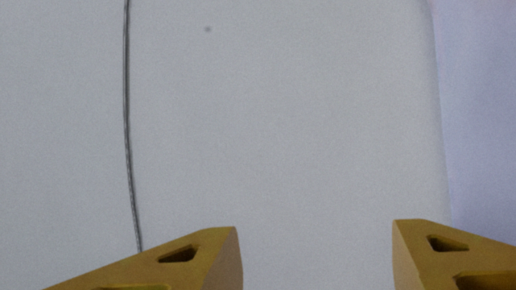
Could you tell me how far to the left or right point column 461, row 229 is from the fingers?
right: 0.05m
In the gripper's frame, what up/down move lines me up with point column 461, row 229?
down: 0.05m
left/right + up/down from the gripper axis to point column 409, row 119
right: 0.03m, down: 0.02m
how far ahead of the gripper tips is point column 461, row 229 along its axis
around 0.06m
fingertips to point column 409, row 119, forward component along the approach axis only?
around 0.07m
